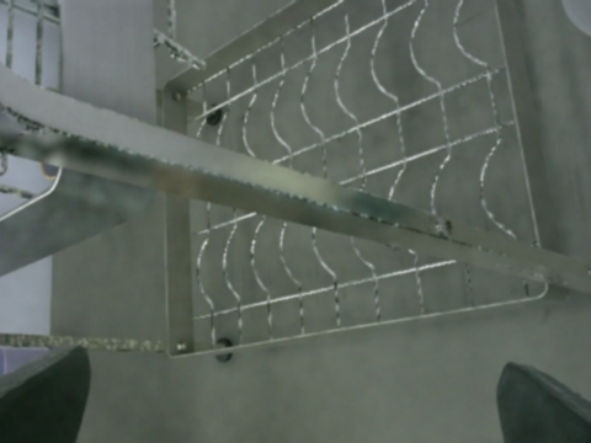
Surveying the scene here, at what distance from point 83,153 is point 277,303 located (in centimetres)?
47.9

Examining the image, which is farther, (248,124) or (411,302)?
(248,124)

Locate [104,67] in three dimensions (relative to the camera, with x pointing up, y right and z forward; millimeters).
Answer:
(43, -54, 184)

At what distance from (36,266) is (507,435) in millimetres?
992

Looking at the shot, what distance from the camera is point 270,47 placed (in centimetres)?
69.2

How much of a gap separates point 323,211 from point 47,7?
1071 mm

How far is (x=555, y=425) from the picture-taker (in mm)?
115

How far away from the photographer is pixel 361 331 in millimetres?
477

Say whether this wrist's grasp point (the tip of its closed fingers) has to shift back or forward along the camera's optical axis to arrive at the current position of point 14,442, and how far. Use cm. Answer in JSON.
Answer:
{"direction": "back", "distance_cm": 3.1}

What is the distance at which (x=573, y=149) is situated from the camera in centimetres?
45.1

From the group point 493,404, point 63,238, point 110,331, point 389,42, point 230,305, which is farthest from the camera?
point 110,331

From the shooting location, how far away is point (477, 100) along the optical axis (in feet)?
1.670

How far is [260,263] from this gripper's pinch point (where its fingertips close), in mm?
514

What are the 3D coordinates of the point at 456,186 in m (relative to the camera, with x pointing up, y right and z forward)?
(0.027, 0.125, 0.510)

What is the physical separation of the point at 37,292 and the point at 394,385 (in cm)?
68.7

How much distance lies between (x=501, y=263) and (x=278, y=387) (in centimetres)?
34.6

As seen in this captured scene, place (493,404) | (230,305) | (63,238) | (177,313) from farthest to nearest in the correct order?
(230,305) → (177,313) → (493,404) → (63,238)

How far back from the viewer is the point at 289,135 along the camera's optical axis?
65.0 centimetres

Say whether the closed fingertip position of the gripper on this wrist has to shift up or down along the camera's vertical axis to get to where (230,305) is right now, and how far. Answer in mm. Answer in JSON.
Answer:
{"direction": "down", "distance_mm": 60}

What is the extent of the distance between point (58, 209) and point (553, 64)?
0.397 metres

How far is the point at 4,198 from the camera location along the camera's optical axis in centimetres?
101.4

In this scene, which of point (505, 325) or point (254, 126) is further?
point (254, 126)

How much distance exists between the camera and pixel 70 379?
134mm

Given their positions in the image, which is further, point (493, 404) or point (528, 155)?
point (493, 404)

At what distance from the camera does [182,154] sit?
17.1 cm

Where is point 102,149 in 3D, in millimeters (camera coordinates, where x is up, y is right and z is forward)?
(17, -46, 157)

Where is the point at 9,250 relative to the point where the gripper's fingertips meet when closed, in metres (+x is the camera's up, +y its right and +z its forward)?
(0.017, -0.096, 0.080)
